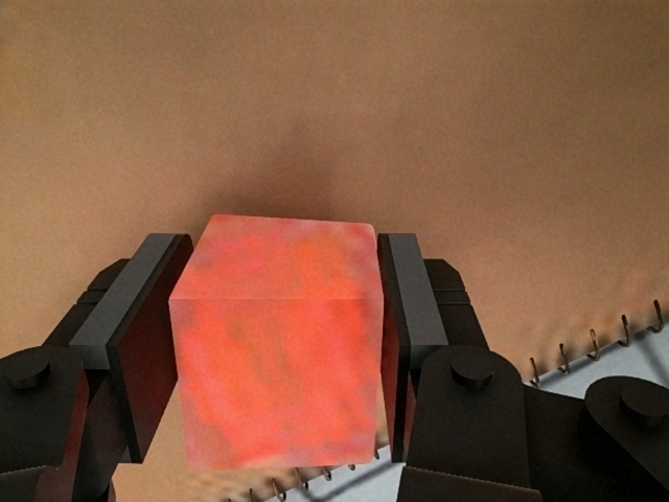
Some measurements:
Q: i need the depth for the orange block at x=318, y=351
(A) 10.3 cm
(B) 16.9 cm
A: A
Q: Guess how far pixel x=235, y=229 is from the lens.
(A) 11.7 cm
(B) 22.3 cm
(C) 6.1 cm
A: A
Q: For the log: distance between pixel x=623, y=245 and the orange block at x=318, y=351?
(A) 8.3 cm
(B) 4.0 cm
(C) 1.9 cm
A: A
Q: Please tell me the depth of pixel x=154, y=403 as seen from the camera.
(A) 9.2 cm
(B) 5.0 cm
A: A
